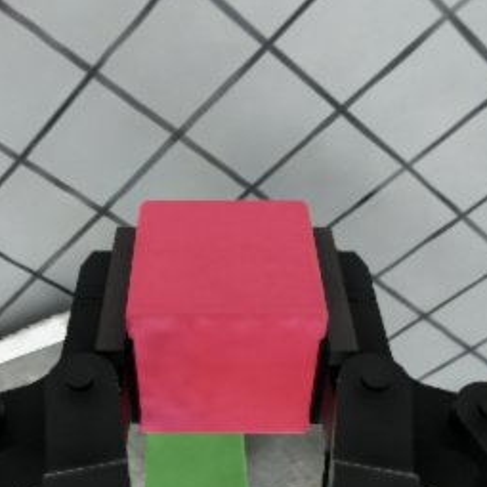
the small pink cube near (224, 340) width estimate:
0.035 metres
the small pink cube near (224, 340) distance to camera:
0.124 metres
